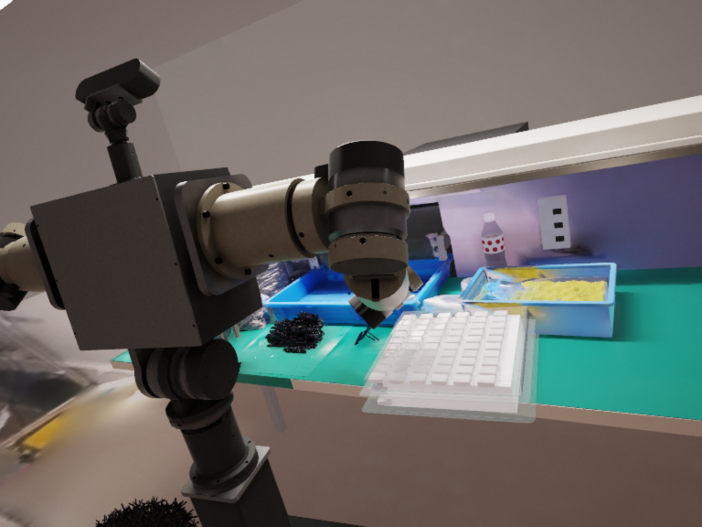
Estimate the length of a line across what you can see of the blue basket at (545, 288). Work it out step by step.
Real size: about 33.4 cm
Opposite edges: (461, 293), (615, 300)
Size in pixels = sqrt((615 - 461)^2 + (300 - 293)^2) = 154 px
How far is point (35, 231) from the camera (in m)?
0.76
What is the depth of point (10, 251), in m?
0.86
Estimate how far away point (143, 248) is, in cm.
66.7
